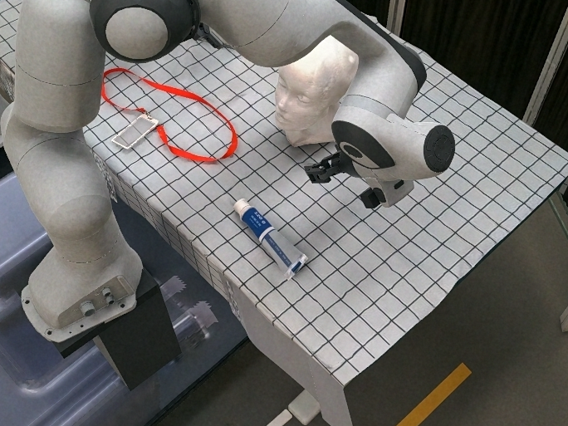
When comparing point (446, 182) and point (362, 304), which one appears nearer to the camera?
point (362, 304)

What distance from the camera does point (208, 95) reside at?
158.7cm

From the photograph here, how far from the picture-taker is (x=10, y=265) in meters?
1.325

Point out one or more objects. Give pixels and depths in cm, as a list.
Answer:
- card holder (125, 139): 150.5 cm
- red lanyard (229, 152): 147.5 cm

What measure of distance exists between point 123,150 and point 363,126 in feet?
2.215

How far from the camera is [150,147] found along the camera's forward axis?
1.506 meters

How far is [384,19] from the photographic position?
2151 mm

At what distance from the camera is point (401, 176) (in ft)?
3.520

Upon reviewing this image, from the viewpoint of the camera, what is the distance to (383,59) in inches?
40.17

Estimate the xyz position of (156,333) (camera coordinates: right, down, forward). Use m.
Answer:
(-0.264, 0.249, 1.454)

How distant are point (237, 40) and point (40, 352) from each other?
3.158ft

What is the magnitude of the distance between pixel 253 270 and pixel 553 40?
3.450ft

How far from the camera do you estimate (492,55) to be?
1.972 meters

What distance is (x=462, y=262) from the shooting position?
1.332 m

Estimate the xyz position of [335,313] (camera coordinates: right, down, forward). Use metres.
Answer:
(0.093, 0.183, 1.283)

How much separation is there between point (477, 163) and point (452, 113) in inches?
5.59

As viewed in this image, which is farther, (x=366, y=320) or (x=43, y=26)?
(x=366, y=320)

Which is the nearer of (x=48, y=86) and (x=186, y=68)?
(x=48, y=86)
